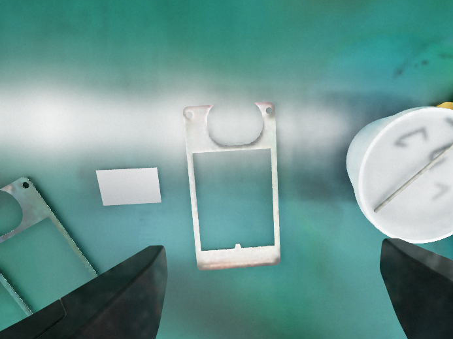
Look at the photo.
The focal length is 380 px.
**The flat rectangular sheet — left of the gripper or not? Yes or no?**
yes

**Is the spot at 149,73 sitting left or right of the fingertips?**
left

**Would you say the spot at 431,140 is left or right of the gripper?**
right

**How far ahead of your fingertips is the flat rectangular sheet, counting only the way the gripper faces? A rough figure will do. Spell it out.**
four inches

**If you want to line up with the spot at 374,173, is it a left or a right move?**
right

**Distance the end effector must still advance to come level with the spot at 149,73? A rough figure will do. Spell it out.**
five inches

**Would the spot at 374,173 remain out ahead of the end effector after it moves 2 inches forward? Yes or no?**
yes

